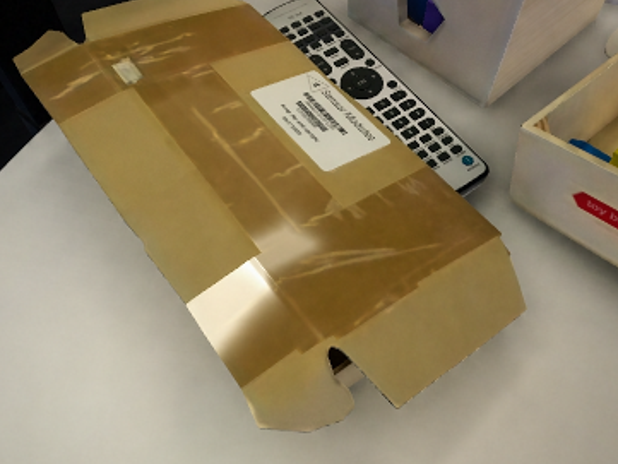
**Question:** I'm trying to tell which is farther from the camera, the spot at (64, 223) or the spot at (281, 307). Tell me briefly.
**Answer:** The spot at (64, 223) lies farther out.

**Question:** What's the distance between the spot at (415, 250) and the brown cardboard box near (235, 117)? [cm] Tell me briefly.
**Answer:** About 12.8 centimetres, straight-line.

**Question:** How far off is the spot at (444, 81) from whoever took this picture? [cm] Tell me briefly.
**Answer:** The spot at (444, 81) sits about 42.8 centimetres away.

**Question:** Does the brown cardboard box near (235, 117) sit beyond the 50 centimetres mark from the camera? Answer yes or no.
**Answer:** no

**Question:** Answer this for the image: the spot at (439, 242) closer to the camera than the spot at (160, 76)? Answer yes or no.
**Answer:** yes

